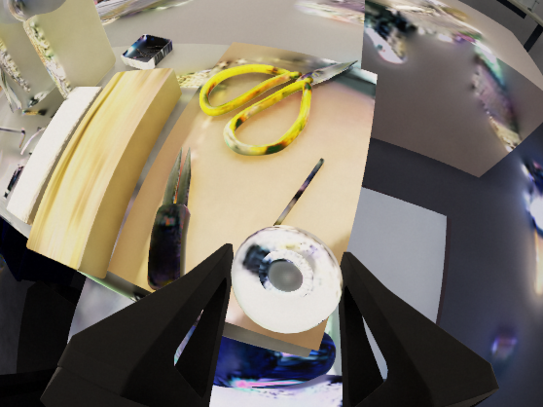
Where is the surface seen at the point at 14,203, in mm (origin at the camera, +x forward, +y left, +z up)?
(153, 244, 2)

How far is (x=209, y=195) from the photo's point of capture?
180mm

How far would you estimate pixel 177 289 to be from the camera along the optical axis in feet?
0.212

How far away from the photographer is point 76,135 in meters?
0.171

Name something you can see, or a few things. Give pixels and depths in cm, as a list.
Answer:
- white thread spool (276,284): 9.4 cm
- yellow handled scissors (307,82): 20.9 cm
- light yellow block (79,212): 14.4 cm
- thin dark rod (284,214): 16.9 cm

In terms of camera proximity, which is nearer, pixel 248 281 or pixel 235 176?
pixel 248 281

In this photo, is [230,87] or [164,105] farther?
[230,87]

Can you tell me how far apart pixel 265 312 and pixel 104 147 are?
0.561ft

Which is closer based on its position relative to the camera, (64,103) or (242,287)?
(242,287)

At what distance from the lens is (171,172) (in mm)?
180

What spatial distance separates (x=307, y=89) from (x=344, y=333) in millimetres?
191

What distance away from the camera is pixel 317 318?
80mm

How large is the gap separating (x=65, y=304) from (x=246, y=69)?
2.821 ft

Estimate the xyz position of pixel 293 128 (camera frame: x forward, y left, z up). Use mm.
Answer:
(192, -17, 59)

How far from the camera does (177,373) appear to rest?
5.2 centimetres

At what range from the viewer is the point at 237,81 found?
0.228 meters

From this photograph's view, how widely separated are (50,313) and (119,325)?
37.19 inches

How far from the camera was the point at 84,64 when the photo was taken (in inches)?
8.18
